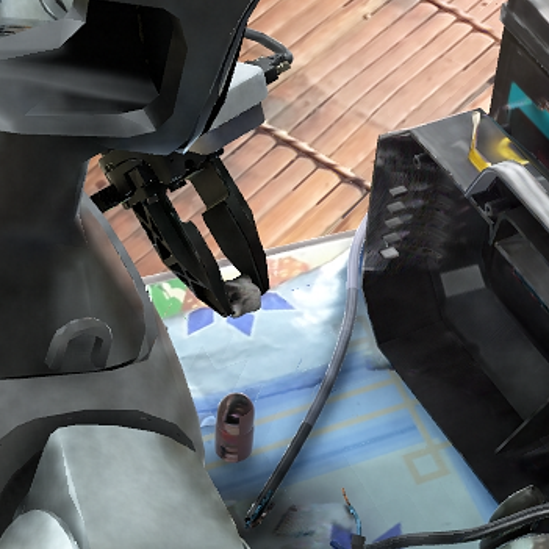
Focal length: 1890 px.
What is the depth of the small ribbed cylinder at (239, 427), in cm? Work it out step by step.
Physical size ~ 2.2 cm
Edges: (214, 427), (254, 427)
Size in the image = 254 - 214 = 40 px
Distance from the camera = focal length * physical size / size in the image = 1890 * 2.2 / 40 = 104.0 cm
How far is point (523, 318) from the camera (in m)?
1.06
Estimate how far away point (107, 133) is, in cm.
62.6
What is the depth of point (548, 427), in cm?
102.8
